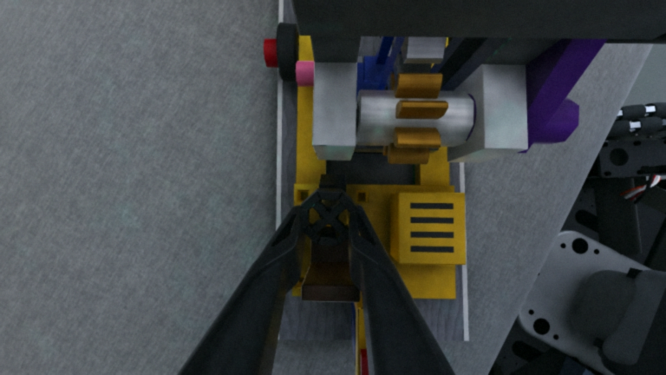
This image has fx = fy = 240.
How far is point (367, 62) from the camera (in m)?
0.105
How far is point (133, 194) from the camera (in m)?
0.160
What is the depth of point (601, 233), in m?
0.392
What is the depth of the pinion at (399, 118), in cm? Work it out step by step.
True size ≈ 2.7 cm
Edges: (359, 118), (473, 118)
Apparent size = 473 - 359 = 114 px
Distance from the camera = focal length · true size / apparent size = 240 · 2.7 / 114 = 5.7 cm
